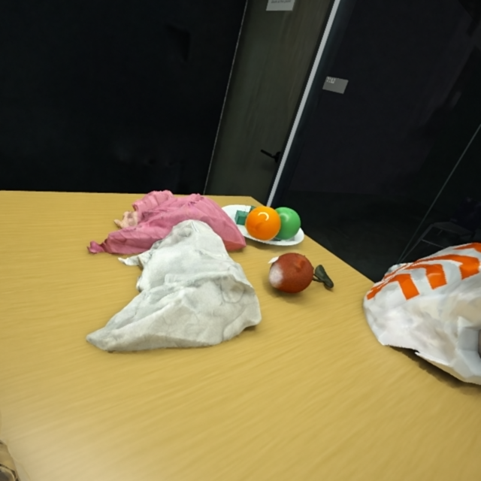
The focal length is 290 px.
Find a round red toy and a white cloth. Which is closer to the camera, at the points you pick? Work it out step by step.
Round red toy: pixel (296, 280), depth ≈ 49.9 cm
White cloth: pixel (189, 289), depth ≈ 38.8 cm
Comparison: 38.8 < 49.9
Closer to the camera: white cloth
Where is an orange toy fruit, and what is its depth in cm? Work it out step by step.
Location: (264, 222)
Edge pixels: (245, 223), (280, 223)
Apparent size = 280 - 245 = 35 px
True size ≈ 7.7 cm
Depth = focal length * true size / apparent size = 290 * 7.7 / 35 = 63.8 cm
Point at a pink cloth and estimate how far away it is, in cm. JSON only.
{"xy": [132, 239], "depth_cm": 51.2}
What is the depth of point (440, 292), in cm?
46.0
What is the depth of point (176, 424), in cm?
28.8
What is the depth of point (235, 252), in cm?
62.7
